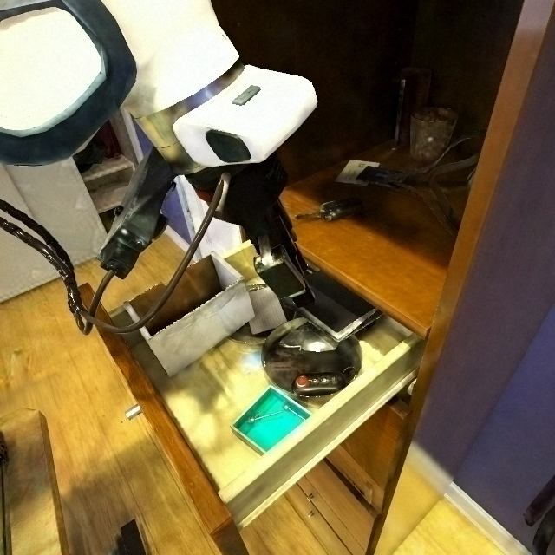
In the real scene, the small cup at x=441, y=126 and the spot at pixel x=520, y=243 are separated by 31.6 centimetres, point to point.
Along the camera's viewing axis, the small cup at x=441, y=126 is 59.3 centimetres out.
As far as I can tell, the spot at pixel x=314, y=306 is 50.4 centimetres from the camera.
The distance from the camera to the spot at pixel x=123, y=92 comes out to 22.0 centimetres.
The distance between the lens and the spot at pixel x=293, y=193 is 59.7 centimetres.
